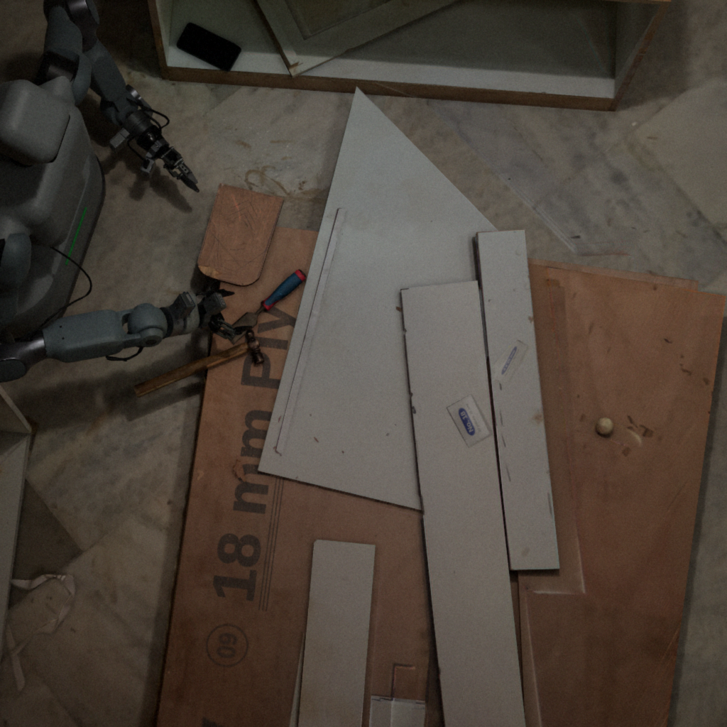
Before I do anything, I need to know how wide the white narrow board at (x=512, y=416) is. Use feet.
Roughly 0.4ft
how far is the white board at (x=484, y=625) from the chisel at (x=275, y=298) in real life
Use feet.
Roughly 3.2ft
Sanity check: how long is the white narrow board at (x=512, y=416) really? Use feet.
Roughly 2.9ft
